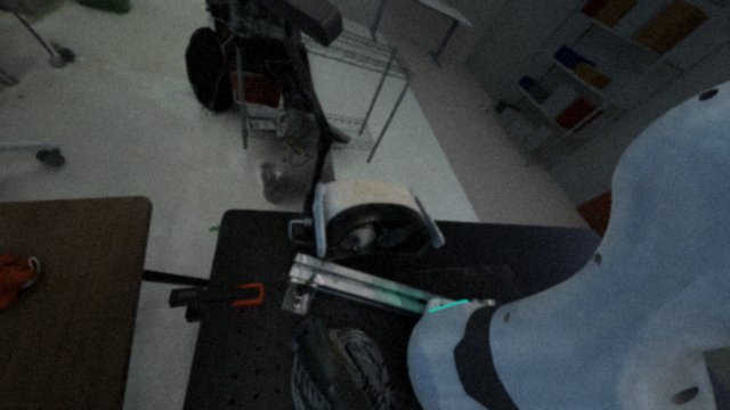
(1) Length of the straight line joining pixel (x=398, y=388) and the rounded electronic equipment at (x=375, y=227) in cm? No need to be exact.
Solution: Roughly 24 centimetres
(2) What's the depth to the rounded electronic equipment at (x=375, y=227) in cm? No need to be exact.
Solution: Roughly 35 centimetres
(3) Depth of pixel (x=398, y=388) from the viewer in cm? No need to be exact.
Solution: Roughly 33 centimetres
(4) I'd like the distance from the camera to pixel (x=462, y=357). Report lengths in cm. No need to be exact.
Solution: Roughly 24 centimetres
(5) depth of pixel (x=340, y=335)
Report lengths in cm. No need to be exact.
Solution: Roughly 33 centimetres
